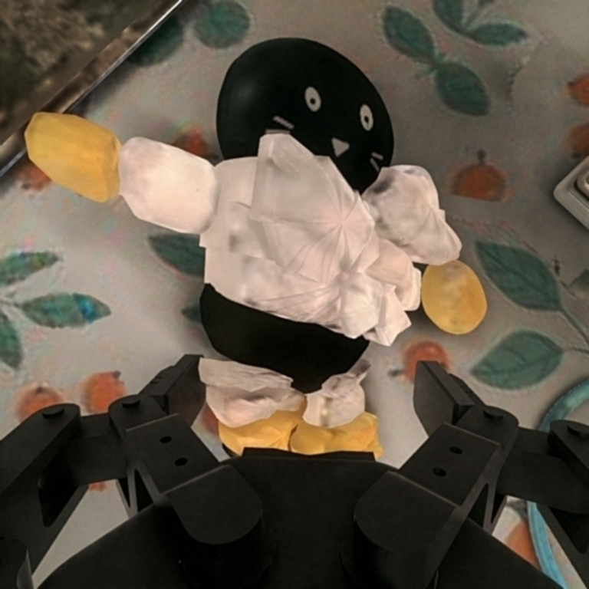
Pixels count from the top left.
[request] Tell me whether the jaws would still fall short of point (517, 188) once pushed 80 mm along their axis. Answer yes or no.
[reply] no
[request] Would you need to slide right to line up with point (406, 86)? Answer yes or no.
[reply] yes
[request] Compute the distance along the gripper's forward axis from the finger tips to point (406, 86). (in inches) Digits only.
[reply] 3.0
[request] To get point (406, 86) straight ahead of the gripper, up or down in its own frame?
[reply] up
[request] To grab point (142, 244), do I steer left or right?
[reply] left
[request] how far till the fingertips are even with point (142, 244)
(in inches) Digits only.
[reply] 1.7
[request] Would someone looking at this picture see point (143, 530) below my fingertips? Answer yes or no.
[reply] yes
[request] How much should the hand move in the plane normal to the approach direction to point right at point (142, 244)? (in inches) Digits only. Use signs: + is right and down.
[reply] [-3.4, -2.0]
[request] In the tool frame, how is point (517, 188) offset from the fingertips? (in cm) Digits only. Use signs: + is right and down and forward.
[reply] [10.8, -8.0, 5.8]
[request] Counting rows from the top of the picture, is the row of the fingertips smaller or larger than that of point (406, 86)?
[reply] larger
